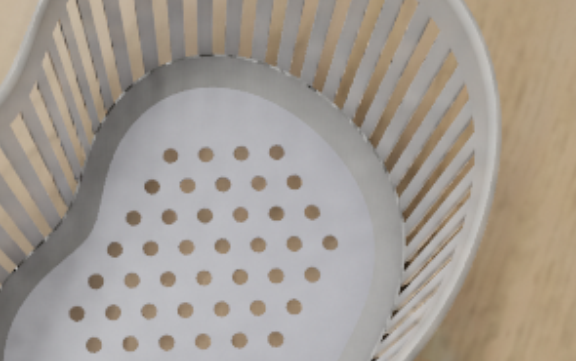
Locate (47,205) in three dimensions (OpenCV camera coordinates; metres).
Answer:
(-0.057, 0.006, 0.332)

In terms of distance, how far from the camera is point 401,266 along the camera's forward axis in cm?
35.0

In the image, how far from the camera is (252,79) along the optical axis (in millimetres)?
366

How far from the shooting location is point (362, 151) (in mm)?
361

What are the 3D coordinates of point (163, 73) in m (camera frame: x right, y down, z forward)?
(-0.032, -0.028, 0.363)

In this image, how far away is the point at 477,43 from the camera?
0.905 ft

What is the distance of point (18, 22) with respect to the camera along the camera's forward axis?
37.1 cm

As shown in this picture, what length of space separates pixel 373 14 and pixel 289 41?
39 millimetres

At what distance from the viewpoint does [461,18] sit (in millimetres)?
278

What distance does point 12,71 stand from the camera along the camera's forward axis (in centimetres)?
26.7

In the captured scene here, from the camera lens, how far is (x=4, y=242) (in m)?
0.326
